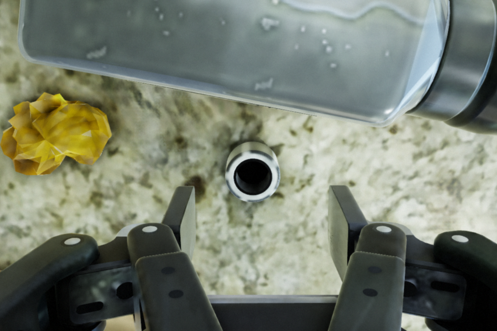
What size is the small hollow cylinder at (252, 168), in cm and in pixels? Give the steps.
Real size ~ 2.6 cm
Edges: (252, 141), (252, 202)
Size in pixels = 202 - 141 = 61 px
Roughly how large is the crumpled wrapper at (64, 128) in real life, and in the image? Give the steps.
Real size ~ 4.7 cm
Edges: (0, 142), (107, 120)
Size in pixels = sqrt((107 - 0)**2 + (142 - 120)**2) = 109 px
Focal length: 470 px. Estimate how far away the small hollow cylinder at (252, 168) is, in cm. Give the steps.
Depth = focal length * real size / size in pixels = 470 * 2.6 / 61 = 20.0 cm
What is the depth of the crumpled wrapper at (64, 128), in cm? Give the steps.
Depth = focal length * real size / size in pixels = 470 * 4.7 / 109 = 20.3 cm
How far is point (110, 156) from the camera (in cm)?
21.0
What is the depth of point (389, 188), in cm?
21.5
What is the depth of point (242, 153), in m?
0.194
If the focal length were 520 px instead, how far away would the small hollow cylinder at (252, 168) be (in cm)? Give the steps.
Depth = focal length * real size / size in pixels = 520 * 2.6 / 61 = 22.2 cm
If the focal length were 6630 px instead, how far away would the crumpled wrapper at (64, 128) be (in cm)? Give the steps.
Depth = focal length * real size / size in pixels = 6630 * 4.7 / 109 = 285.9 cm
